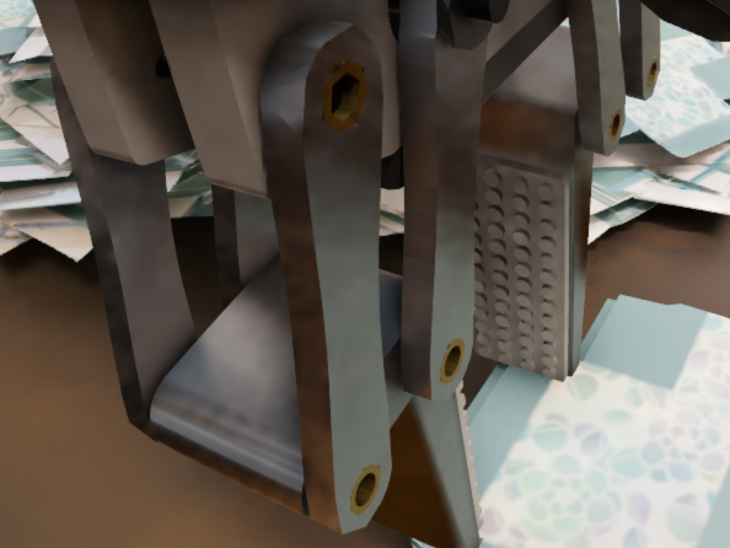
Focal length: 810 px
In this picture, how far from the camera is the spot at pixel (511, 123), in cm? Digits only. 13.3
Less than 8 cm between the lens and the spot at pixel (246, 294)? no
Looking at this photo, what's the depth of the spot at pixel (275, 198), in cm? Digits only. 6.7
